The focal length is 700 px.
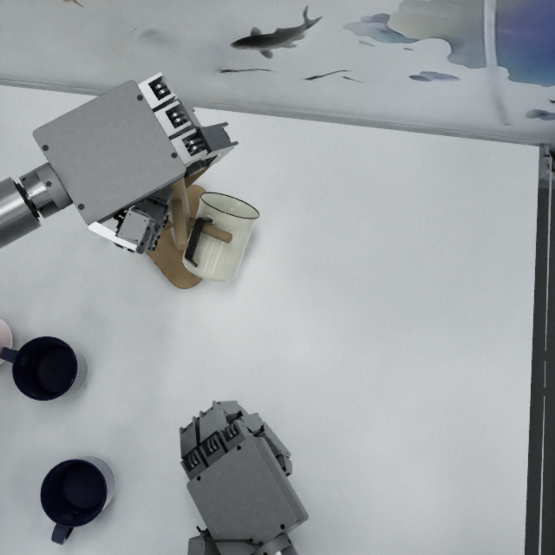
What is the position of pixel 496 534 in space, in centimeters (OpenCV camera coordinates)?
(30.9, 36.3, 98.9)

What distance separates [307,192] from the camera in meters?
1.053

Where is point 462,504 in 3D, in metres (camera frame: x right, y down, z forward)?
(0.262, 0.321, 0.992)

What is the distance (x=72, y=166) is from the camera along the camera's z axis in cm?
61.3

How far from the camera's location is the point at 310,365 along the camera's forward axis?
1.009 metres

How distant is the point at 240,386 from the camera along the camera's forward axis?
99.6 centimetres

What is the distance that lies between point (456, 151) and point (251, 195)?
0.326 metres

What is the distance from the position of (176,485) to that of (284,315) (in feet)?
0.921

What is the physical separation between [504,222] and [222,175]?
0.435 metres

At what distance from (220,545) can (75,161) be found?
0.420m

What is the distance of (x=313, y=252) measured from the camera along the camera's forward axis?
103.8 centimetres

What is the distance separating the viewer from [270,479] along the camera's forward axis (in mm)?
733

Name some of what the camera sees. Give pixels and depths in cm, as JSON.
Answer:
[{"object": "cream mug", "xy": [235, 212], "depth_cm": 96.3}, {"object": "dark blue mug", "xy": [89, 492], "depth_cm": 94.9}]

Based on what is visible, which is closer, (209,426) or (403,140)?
(209,426)

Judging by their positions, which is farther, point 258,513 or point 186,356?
point 186,356

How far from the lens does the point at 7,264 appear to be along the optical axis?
0.999m

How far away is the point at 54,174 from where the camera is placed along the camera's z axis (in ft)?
1.989
